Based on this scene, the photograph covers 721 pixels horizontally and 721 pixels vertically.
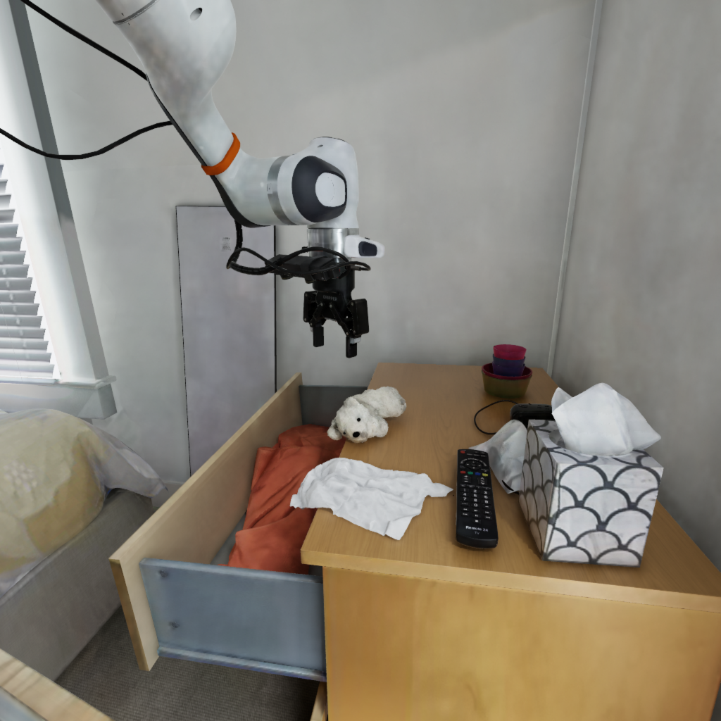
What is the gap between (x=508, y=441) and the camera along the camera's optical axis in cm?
65.9

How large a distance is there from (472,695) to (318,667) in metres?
0.21

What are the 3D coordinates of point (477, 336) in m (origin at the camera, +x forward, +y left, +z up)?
(1.264, -0.366, 0.076)

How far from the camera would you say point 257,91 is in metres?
1.18

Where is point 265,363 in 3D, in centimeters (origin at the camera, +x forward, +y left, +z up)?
(136.6, 32.2, -1.1)

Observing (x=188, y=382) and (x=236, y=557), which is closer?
(x=236, y=557)

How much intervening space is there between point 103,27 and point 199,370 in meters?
1.07

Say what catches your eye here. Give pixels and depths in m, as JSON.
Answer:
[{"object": "patterned tissue box", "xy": [567, 506], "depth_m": 0.454}, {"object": "black remote control", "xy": [474, 472], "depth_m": 0.614}, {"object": "flat white paper towel", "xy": [372, 491], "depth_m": 0.592}, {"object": "white plush dog", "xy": [368, 417], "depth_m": 0.759}, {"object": "red rimmed bowl", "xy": [503, 388], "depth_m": 0.951}]

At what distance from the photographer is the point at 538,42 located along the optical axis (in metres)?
1.02

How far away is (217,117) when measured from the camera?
53.7cm

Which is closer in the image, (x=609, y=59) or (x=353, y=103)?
(x=609, y=59)

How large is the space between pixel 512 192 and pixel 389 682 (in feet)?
3.74

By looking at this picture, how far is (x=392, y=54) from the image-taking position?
3.565 feet

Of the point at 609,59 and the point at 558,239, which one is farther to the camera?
the point at 558,239

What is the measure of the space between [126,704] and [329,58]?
1764mm

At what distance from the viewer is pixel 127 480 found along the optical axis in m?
1.18

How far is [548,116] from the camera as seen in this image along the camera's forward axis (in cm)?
106.1

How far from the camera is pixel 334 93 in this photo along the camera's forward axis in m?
1.14
